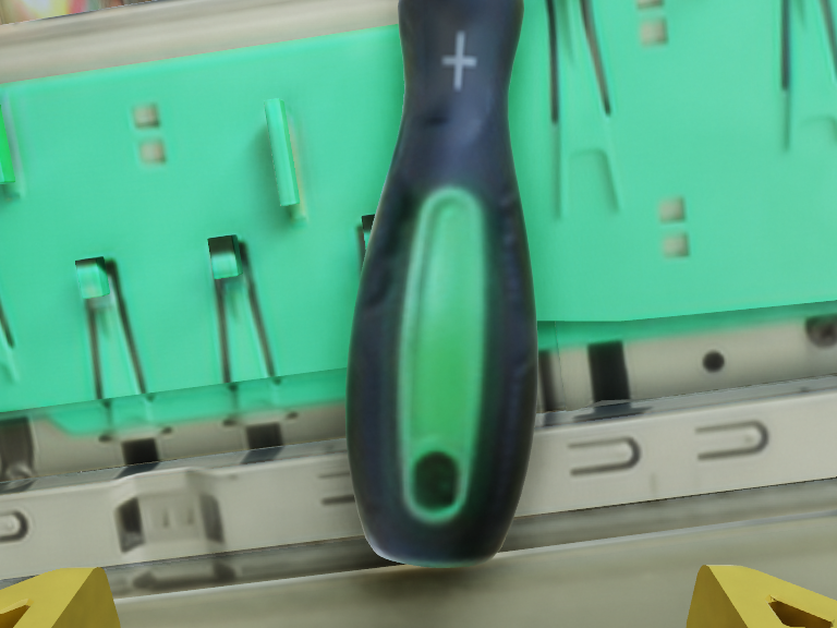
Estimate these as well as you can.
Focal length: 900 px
How far must you still advance to be level with pixel (48, 412)? 7.3 cm
Measure the sideways offset of pixel (195, 182) from the jaws. left 4.1 cm
how far do I still have to push forward to be even with pixel (335, 395) 7.2 cm
Pixel (48, 412) is on the left or the right of the end effector? left
